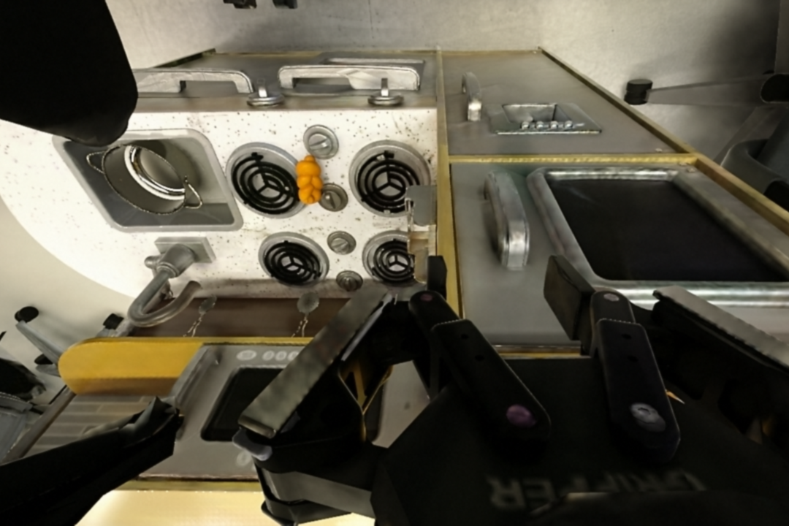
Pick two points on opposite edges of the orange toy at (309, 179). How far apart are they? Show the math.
Physical span ≈ 7.6 cm
Edge pixels: (307, 155), (312, 203)
Apparent span = √((312 - 307)² + (203 - 155)²) = 48 px
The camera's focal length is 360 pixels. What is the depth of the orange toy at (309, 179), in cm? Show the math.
Depth = focal length · physical span / apparent span = 360 · 7.6 / 48 = 57.0 cm
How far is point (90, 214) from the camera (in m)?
0.644
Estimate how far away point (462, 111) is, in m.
0.527
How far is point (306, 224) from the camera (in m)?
0.648
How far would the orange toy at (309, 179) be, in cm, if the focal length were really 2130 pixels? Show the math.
Depth = focal length · physical span / apparent span = 2130 · 7.6 / 48 = 337.2 cm
